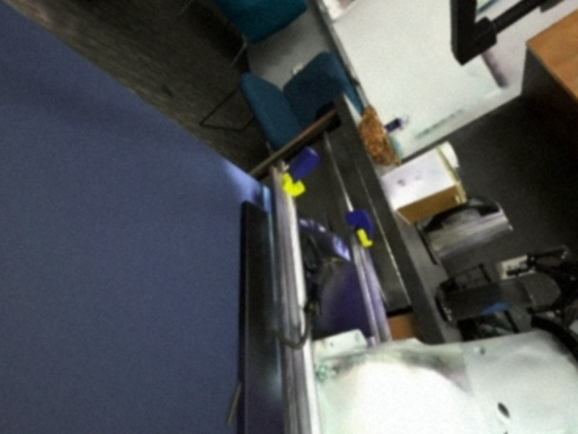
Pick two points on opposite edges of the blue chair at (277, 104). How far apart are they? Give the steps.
Actual size ≈ 87.3 cm
Endpoints: (222, 129), (345, 74)
Apparent size = √((345 − 222)² + (129 − 74)²) = 135 px
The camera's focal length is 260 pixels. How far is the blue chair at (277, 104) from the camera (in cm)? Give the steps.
Distance from the camera = focal length × actual size ÷ apparent size = 260 × 87.3 ÷ 135 = 168.1 cm
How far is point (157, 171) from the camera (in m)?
0.248
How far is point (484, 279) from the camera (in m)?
1.001
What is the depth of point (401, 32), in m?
1.599
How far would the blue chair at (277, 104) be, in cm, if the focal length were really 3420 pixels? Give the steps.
Distance from the camera = focal length × actual size ÷ apparent size = 3420 × 87.3 ÷ 135 = 2211.6 cm
